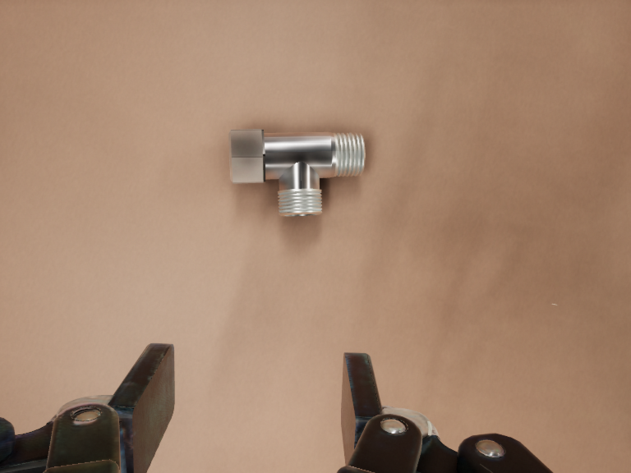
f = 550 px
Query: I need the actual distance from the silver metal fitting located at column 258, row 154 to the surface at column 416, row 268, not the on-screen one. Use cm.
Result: Measured in 3D, the distance from the silver metal fitting located at column 258, row 154 to the surface at column 416, row 268 is 8.9 centimeters.
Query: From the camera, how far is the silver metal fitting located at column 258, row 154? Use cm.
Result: Seen from the camera, the silver metal fitting located at column 258, row 154 lies at a depth of 22.8 centimeters.
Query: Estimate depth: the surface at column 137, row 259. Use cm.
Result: The camera sees the surface at column 137, row 259 at a depth of 24.8 centimeters.
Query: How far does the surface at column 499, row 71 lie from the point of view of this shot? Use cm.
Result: In this image, the depth of the surface at column 499, row 71 is roughly 26.3 centimeters.
